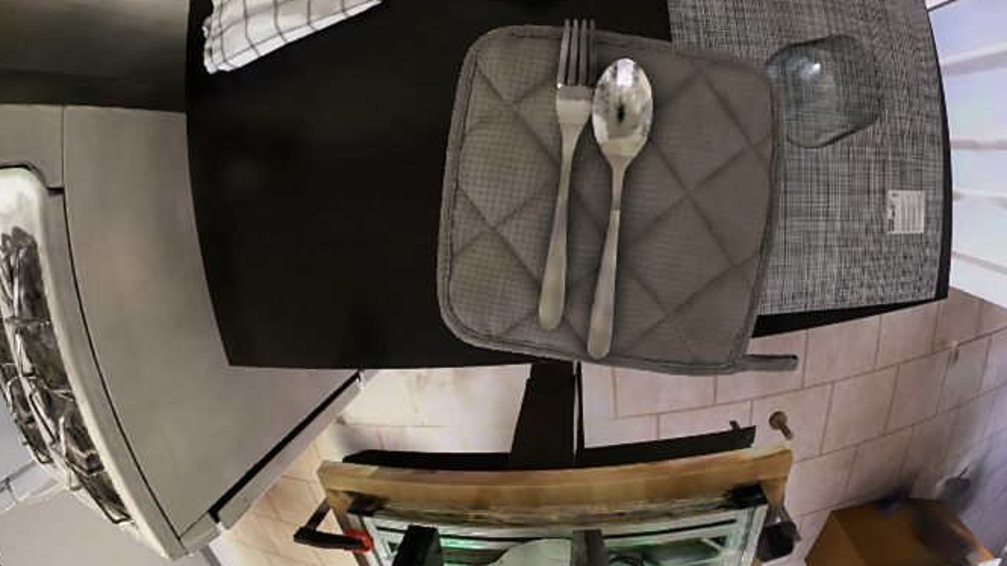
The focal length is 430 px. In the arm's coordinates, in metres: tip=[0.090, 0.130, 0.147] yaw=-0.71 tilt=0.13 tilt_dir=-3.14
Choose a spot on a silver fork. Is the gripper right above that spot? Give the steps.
Silver fork: at (571, 99)
Where the gripper would land: (549, 329)
Offset right in the image ≈ 0.012 m
Offset up in the image ≈ 0.137 m
Image right, in the arm's axes = (cos(yaw), sin(yaw)) = (cos(-0.71), sin(-0.71)) = (0.758, -0.652)
Image up, in the arm's axes = (-sin(yaw), cos(yaw)) = (0.652, 0.758)
Move = offset right × image right + offset up × image up = 0.012 × (0.758, -0.652) + 0.137 × (0.652, 0.758) = (0.098, 0.096) m
Target = tip + move = (0.090, 0.130) + (0.098, 0.096) = (0.188, 0.226) m
Length of the move = √(0.098² + 0.096²) = 0.137 m
Lined up (within 0.02 m)? 0.137 ≥ 0.02, so no
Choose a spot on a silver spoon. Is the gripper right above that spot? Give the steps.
Silver spoon: at (627, 100)
Where the gripper would land: (549, 329)
Offset right in the image ≈ 0.044 m
Offset up in the image ≈ 0.136 m
Image right, in the arm's axes = (cos(yaw), sin(yaw)) = (cos(-0.71), sin(-0.71)) = (0.758, -0.652)
Image up, in the arm's axes = (-sin(yaw), cos(yaw)) = (0.652, 0.758)
Move = offset right × image right + offset up × image up = 0.044 × (0.758, -0.652) + 0.136 × (0.652, 0.758) = (0.122, 0.074) m
Target = tip + move = (0.090, 0.130) + (0.122, 0.074) = (0.212, 0.204) m
Length of the move = √(0.122² + 0.074²) = 0.143 m
Lined up (within 0.02 m)? 0.143 ≥ 0.02, so no
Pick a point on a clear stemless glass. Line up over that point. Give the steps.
Clear stemless glass: at (853, 88)
Where the gripper would land: (549, 329)
Offset right in the image ≈ 0.253 m
Offset up in the image ≈ 0.179 m
Image right, in the arm's axes = (cos(yaw), sin(yaw)) = (cos(-0.71), sin(-0.71)) = (0.758, -0.652)
Image up, in the arm's axes = (-sin(yaw), cos(yaw)) = (0.652, 0.758)
Move = offset right × image right + offset up × image up = 0.253 × (0.758, -0.652) + 0.179 × (0.652, 0.758) = (0.308, -0.029) m
Target = tip + move = (0.090, 0.130) + (0.308, -0.029) = (0.398, 0.101) m
Length of the move = √(0.308² + (-0.029)²) = 0.309 m
Lined up before the move (within 0.02 m)? 0.309 ≥ 0.02, so no
